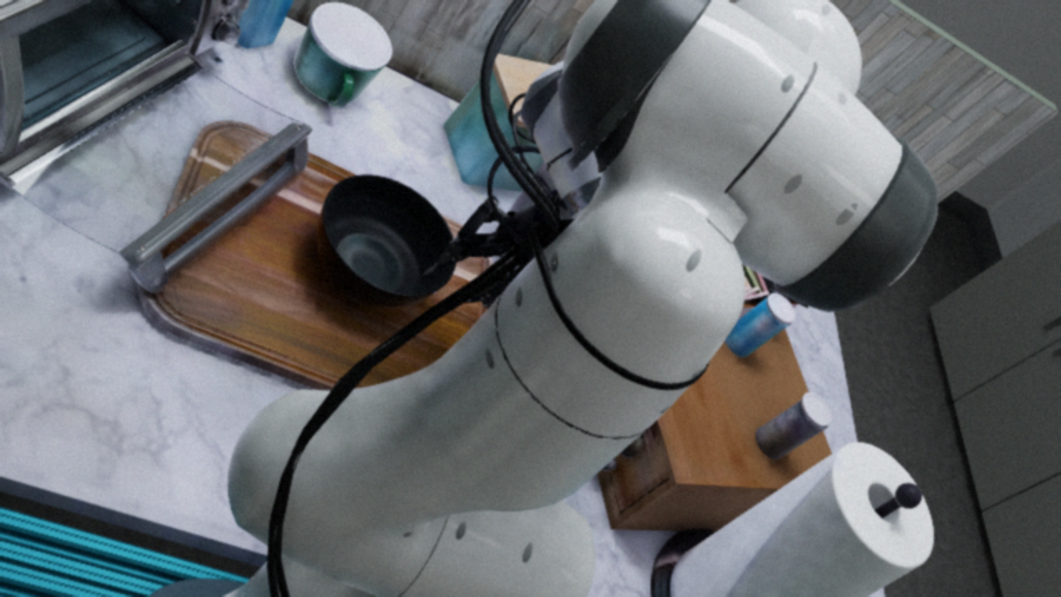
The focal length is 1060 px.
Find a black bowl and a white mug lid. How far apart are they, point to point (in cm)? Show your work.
Black bowl: pixel (369, 213), depth ≈ 127.9 cm
White mug lid: pixel (347, 36), depth ≈ 136.0 cm
Offset in the image plane ≈ 23.6 cm
Depth offset = 136.0 − 127.9 = 8.1 cm
Total distance = √(offset in the image plane² + depth offset²) = √(23.6² + 8.1²) = 25.0 cm
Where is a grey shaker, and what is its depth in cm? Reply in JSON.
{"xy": [796, 424], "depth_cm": 124.6}
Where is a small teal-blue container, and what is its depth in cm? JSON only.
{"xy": [761, 325], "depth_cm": 132.4}
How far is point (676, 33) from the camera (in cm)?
52.4
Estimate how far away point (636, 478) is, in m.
1.238
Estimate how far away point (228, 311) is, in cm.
111.8
